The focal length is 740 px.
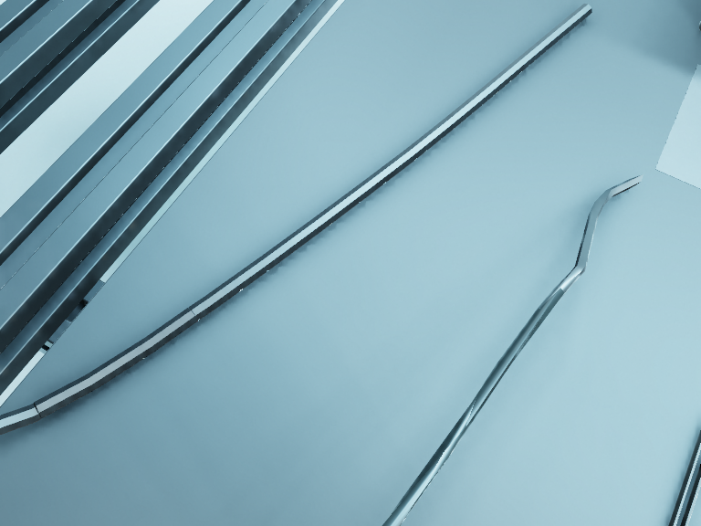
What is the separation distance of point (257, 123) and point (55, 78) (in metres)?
0.089

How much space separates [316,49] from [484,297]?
0.467ft

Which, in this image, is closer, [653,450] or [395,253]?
[653,450]

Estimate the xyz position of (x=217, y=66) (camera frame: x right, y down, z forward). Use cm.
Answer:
(-5.4, -8.0, 30.3)

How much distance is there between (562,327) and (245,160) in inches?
5.68

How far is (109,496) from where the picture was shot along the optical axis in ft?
0.797

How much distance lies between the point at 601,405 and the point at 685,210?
0.326 feet

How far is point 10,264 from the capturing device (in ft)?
0.853

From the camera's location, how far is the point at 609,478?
25.6cm

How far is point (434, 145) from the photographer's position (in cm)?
32.1

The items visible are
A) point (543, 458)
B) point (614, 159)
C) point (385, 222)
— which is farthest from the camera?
point (614, 159)

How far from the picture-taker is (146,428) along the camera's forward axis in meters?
0.254

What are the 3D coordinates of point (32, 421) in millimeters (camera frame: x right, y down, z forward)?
(-105, 52, 247)

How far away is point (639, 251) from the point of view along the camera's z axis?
0.301m

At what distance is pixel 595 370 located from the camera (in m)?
0.275

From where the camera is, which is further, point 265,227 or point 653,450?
point 265,227

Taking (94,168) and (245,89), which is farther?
(245,89)

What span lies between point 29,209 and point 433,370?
0.512 ft

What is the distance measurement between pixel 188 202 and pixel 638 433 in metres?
0.191

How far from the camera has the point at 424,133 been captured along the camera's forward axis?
32.4 cm

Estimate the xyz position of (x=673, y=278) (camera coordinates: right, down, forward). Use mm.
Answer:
(128, 6, 296)

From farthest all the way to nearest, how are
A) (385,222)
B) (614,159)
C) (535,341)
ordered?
(614,159) > (385,222) > (535,341)

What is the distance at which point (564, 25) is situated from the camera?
0.352 meters
